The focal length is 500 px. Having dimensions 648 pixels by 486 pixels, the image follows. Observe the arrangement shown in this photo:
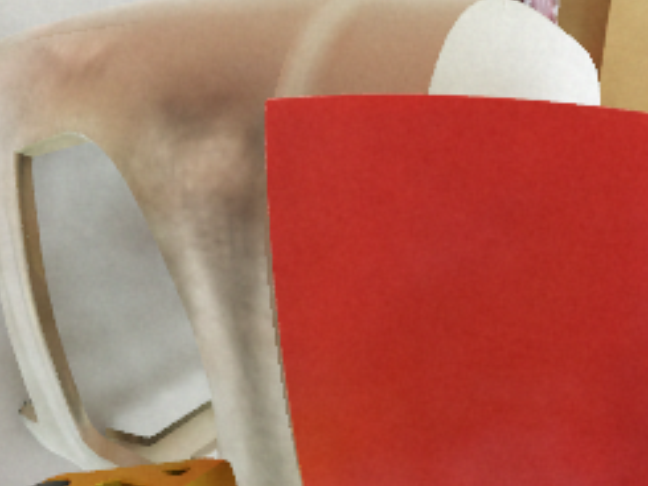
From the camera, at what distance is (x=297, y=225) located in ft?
0.213

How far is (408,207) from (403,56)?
2.27 inches

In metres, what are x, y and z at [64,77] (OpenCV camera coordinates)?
(-0.099, -0.062, 0.163)

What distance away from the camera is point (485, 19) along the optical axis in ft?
0.355

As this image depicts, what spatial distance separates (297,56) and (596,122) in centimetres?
8.3

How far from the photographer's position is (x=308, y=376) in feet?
0.234

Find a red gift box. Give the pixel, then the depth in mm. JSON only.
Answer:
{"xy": [472, 349], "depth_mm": 52}

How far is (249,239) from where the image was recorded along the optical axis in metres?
0.116

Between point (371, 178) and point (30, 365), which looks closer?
point (371, 178)

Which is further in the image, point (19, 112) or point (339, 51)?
point (19, 112)

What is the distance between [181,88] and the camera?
0.125 metres

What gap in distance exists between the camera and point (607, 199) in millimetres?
39

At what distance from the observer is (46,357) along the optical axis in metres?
0.223

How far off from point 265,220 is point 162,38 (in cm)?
7.0

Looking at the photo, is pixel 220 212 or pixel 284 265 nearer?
pixel 284 265

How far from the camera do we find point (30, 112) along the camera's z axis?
179mm

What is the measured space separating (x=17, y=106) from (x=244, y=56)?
0.136 meters

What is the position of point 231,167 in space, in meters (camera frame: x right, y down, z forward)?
(-0.022, -0.018, 0.115)
